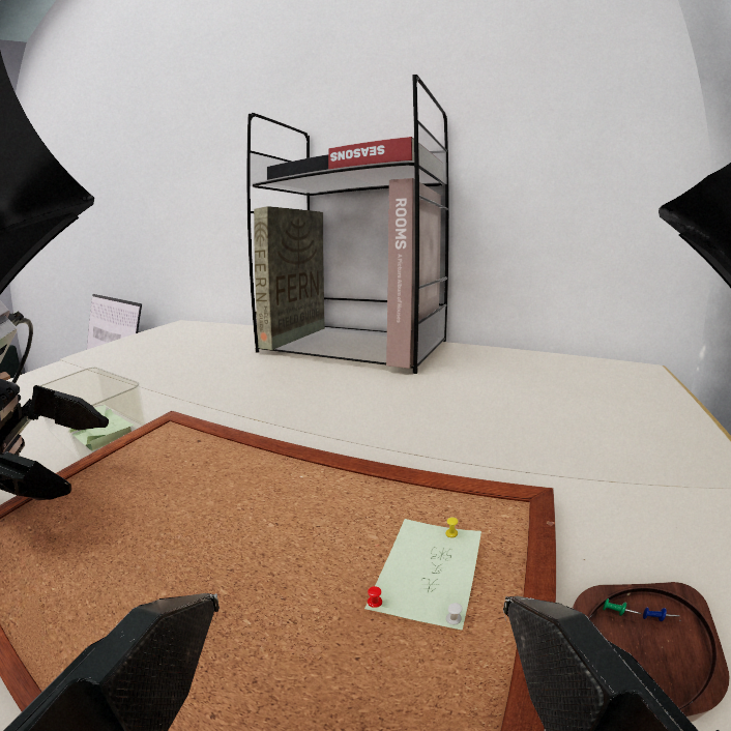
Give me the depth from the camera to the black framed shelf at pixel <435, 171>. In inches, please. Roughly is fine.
21 in

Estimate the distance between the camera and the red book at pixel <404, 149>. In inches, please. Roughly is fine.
18 in

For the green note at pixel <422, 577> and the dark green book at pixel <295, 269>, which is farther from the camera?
the dark green book

